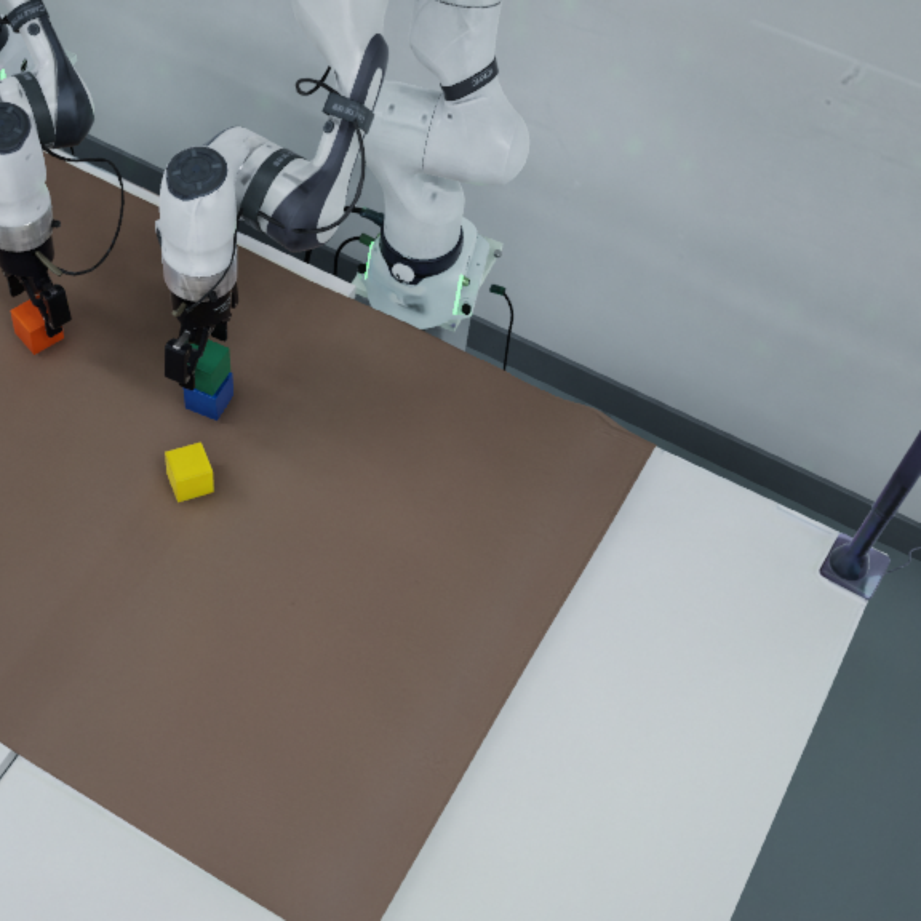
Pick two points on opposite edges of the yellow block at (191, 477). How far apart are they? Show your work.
Real span ≈ 6.6 cm
Endpoints: (182, 447), (197, 496)
Span in pixels = √((197 − 182)² + (496 − 447)²) = 51 px
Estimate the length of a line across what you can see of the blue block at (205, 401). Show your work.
Real span ≈ 6.6 cm
Endpoints: (185, 408), (233, 393)
Span in pixels = √((233 − 185)² + (408 − 393)²) = 50 px
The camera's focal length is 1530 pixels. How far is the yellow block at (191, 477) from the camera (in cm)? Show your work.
Depth = focal length × real span / span in pixels = 1530 × 6.6 / 51 = 198.0 cm
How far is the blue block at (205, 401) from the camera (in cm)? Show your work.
Depth = focal length × real span / span in pixels = 1530 × 6.6 / 50 = 202.0 cm
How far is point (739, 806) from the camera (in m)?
1.767
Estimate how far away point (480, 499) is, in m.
1.979
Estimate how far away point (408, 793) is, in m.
1.752
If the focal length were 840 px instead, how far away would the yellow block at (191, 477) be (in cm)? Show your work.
Depth = focal length × real span / span in pixels = 840 × 6.6 / 51 = 108.7 cm
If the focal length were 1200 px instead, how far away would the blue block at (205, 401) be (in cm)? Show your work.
Depth = focal length × real span / span in pixels = 1200 × 6.6 / 50 = 158.4 cm
